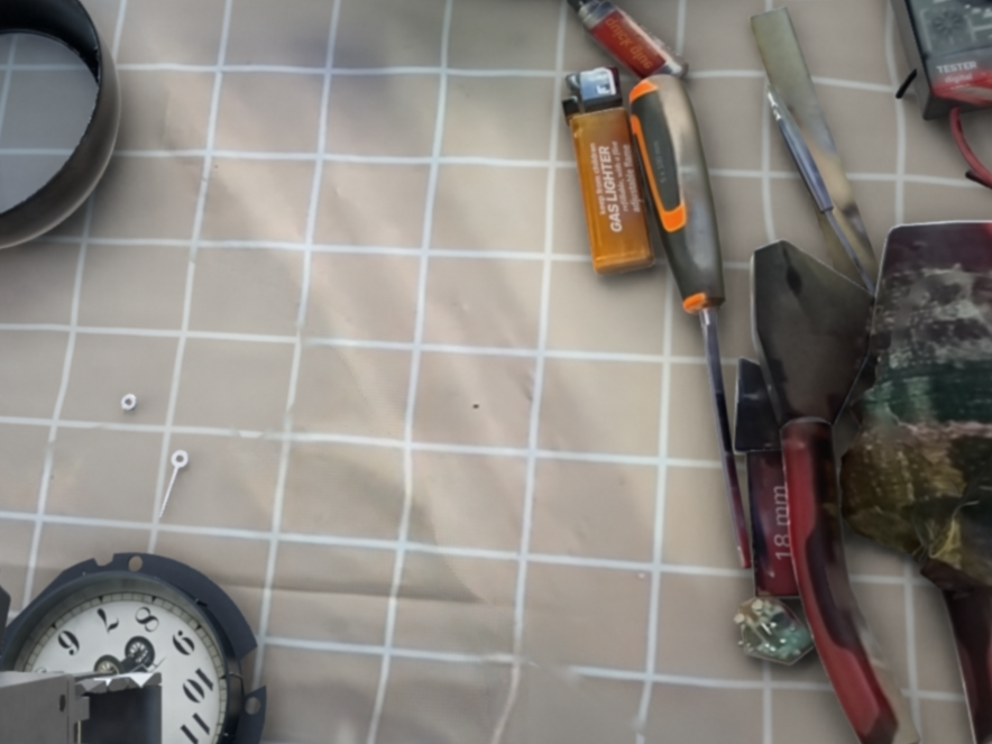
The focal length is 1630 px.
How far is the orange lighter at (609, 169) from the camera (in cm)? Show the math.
Actual size ≈ 2.4 cm
Opposite edges: (579, 176), (637, 164)
Apparent size = √((637 - 579)² + (176 - 164)²) = 59 px
Distance = focal length · actual size / apparent size = 1630 · 2.4 / 59 = 66.3 cm
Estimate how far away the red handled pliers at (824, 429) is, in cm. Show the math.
Actual size ≈ 18.9 cm
Opposite edges: (806, 252), (857, 737)
Apparent size = √((857 - 806)² + (737 - 252)²) = 488 px
Distance = focal length · actual size / apparent size = 1630 · 18.9 / 488 = 63.1 cm
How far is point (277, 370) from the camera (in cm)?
71.2
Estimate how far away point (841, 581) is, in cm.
60.3
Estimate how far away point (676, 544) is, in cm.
65.0
